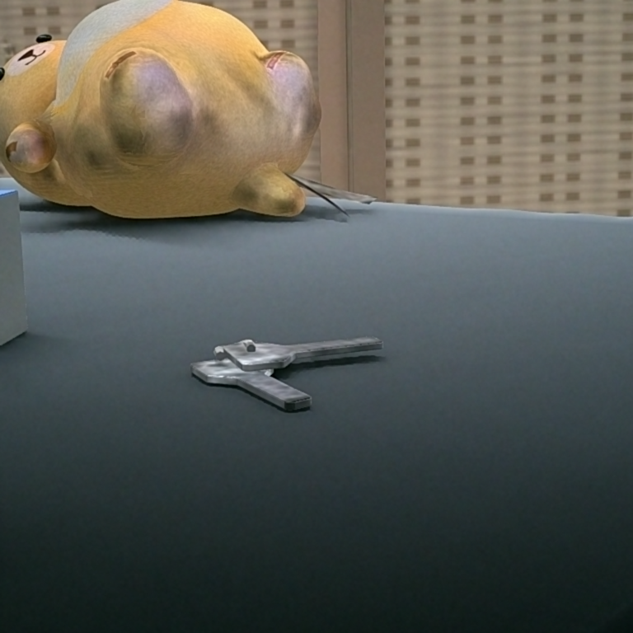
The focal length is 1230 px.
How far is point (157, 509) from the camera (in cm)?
21.2
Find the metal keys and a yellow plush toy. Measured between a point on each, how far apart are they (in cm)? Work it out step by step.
Metal keys: pixel (260, 359), depth ≈ 29.8 cm
Yellow plush toy: pixel (177, 110), depth ≈ 54.2 cm
Difference in the image plane ≈ 11.2 cm
Depth difference = 54.2 - 29.8 = 24.4 cm
Distance = √(difference in the image plane² + depth difference²) = √(11.2² + 24.4²) = 26.8 cm
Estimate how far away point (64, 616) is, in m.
0.171
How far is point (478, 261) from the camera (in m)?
0.470
